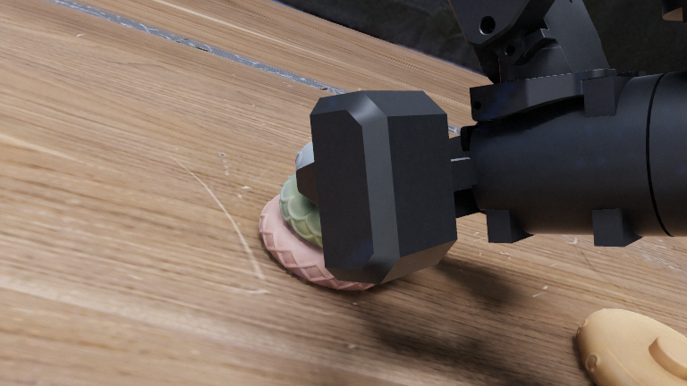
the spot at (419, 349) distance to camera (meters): 0.30
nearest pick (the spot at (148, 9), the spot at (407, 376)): spot at (407, 376)
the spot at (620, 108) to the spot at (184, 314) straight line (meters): 0.18
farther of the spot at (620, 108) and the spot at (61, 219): spot at (61, 219)
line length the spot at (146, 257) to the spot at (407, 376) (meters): 0.13
